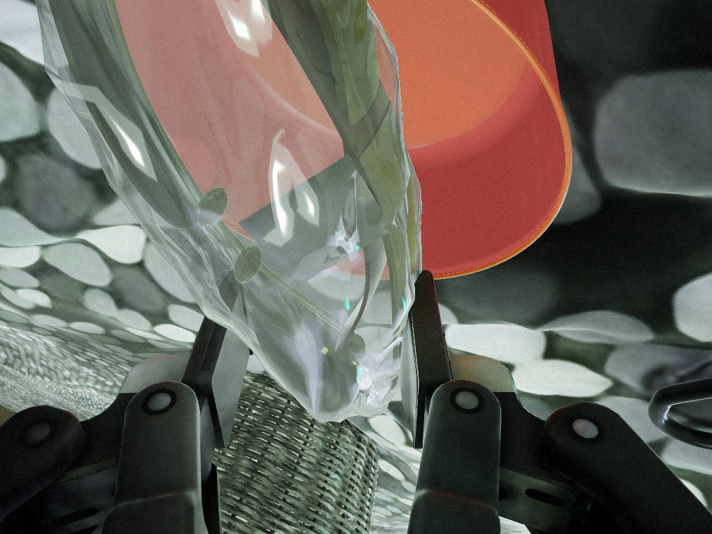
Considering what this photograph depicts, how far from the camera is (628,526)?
77 millimetres

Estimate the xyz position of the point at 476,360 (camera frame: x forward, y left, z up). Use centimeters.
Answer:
(10.8, -2.4, -1.9)

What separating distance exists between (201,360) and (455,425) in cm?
4.9

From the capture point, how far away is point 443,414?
0.090 m

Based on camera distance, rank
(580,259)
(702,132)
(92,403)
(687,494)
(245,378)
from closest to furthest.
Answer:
(687,494), (702,132), (580,259), (245,378), (92,403)

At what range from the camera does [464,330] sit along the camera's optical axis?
245mm

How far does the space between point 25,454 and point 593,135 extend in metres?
0.148

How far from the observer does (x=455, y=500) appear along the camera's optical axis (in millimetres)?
74

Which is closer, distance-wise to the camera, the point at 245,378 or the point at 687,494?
the point at 687,494

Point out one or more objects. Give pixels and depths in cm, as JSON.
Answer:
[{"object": "black hanger", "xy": [688, 392], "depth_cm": 20.1}]

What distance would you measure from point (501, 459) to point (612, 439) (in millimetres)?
18

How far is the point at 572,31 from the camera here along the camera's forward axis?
13.4 centimetres

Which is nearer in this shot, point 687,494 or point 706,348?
point 687,494

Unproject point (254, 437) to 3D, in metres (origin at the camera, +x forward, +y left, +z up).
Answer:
(0.397, 0.075, -0.125)

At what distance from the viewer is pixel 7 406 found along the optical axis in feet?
3.692

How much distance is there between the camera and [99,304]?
0.370 metres

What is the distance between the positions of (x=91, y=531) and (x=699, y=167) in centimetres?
15.0

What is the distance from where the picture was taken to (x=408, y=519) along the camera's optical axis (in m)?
0.637
